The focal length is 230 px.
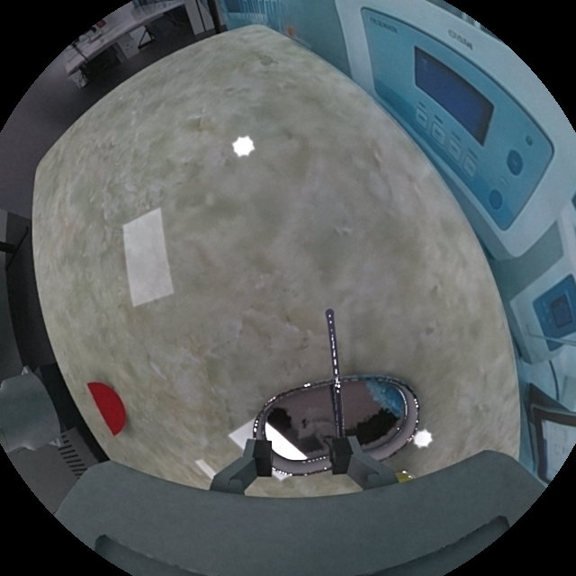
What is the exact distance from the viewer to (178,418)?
22.6 centimetres

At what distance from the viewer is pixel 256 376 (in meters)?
0.230

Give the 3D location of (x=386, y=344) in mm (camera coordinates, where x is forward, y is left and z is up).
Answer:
(232, -111, -63)

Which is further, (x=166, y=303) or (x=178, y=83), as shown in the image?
(x=178, y=83)

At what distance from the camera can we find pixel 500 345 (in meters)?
0.230

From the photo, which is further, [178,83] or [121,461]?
[178,83]

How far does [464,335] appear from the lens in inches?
9.12

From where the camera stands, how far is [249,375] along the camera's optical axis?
230 mm

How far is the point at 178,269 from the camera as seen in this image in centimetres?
23.7

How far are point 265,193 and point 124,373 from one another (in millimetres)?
292

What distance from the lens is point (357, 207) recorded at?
24.1 centimetres

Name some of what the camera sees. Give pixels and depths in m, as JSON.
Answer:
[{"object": "thin rod", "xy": [336, 373], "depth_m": 0.198}, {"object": "red wedge", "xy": [112, 417], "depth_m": 0.210}]

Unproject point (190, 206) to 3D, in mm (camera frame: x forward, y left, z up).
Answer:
(241, 117, 98)

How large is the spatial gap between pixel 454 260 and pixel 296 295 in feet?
0.703

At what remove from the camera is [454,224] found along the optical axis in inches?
9.47

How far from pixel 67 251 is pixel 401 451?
58.6 centimetres

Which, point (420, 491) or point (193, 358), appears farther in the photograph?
point (193, 358)

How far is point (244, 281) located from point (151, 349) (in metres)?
0.144
